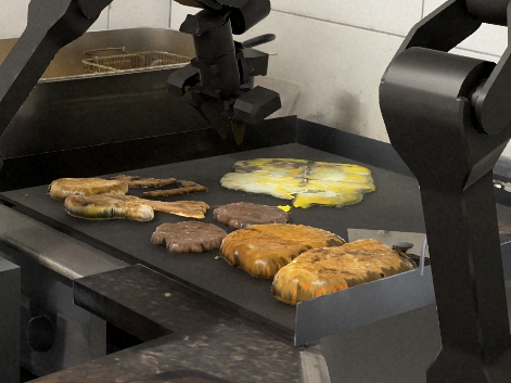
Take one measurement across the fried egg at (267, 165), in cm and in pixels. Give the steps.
Real size ≈ 11.0 cm
Endpoints: (235, 162), (305, 169)
Size in pixels = √((305 − 235)² + (169 − 162)²) = 70 px
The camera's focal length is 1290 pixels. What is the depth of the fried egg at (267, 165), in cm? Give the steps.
Distance from the camera = focal length × real size / size in pixels = 1290 × 11.0 / 70 = 202.7 cm
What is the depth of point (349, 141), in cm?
207.5
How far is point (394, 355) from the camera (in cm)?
160.6
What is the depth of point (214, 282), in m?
1.513
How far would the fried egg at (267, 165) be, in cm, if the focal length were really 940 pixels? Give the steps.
Distance from the camera = focal length × real size / size in pixels = 940 × 11.0 / 70 = 147.7 cm
